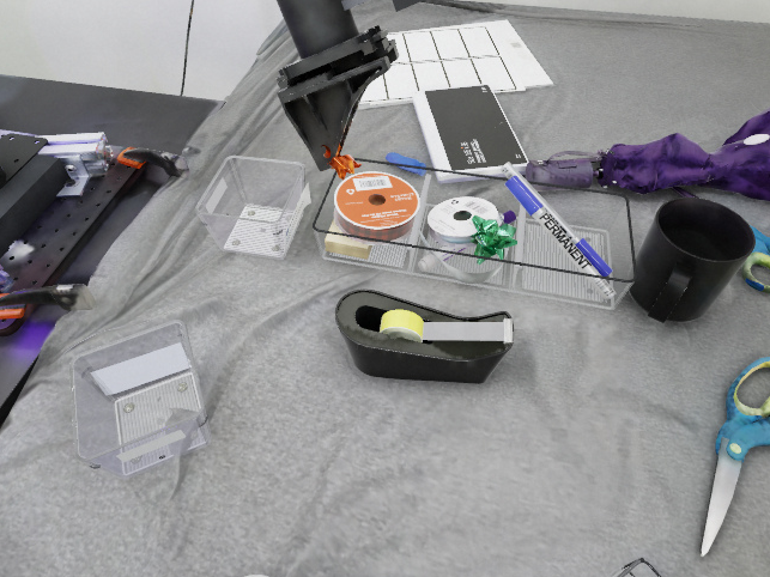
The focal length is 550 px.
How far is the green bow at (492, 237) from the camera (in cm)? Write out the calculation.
True size ≈ 4.9 cm
Edge pixels: (472, 234), (517, 242)
Size in pixels = √((517 − 472)² + (242 − 234)²) = 46 px
Distance = focal length × true size ÷ size in pixels = 550 × 4.9 ÷ 46 = 58.6 cm
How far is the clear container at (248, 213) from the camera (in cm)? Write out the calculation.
True size ≈ 12.1 cm
Edge pixels: (201, 197), (302, 212)
Size in pixels = √((302 − 201)² + (212 − 197)²) = 102 px
Distance = focal length × true size ÷ size in pixels = 550 × 12.1 ÷ 102 = 65.2 cm
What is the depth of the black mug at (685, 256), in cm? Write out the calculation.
True size ≈ 12.5 cm
Edge pixels: (645, 311), (723, 205)
Size in pixels = √((723 − 645)² + (311 − 205)²) = 132 px
Distance = focal length × true size ÷ size in pixels = 550 × 12.5 ÷ 132 = 52.1 cm
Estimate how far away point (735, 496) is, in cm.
44.6
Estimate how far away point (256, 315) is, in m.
0.587
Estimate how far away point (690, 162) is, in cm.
65.7
